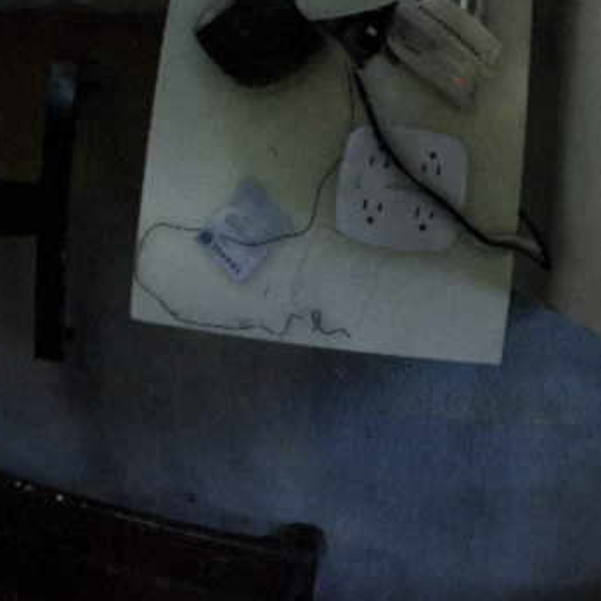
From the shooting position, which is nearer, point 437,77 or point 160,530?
point 437,77

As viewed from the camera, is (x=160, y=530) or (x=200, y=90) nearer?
(x=200, y=90)

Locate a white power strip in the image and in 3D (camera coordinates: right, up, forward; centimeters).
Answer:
[368,182], at (5.7, 9.9, 54.2)

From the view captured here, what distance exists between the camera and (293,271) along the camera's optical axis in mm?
602

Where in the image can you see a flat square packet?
(238, 217)

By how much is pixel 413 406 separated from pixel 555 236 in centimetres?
74.0

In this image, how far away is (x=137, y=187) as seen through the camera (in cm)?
132.4

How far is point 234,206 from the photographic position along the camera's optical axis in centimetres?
60.0

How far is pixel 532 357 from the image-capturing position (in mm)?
1239

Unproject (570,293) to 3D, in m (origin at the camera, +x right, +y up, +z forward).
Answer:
(0.229, 0.000, 0.524)

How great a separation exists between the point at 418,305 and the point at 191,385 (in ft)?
2.798

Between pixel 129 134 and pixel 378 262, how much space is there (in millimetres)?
899

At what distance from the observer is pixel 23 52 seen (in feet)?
4.377

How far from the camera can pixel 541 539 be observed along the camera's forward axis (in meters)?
1.281

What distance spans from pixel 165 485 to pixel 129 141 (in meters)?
0.750

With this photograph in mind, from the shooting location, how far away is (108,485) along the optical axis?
4.656 ft

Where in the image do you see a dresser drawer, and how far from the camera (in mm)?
(45, 584), 1007 mm

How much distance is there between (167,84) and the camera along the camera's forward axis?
0.598 meters

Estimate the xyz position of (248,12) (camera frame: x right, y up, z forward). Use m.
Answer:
(-0.048, 0.249, 0.529)

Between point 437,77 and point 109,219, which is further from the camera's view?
point 109,219
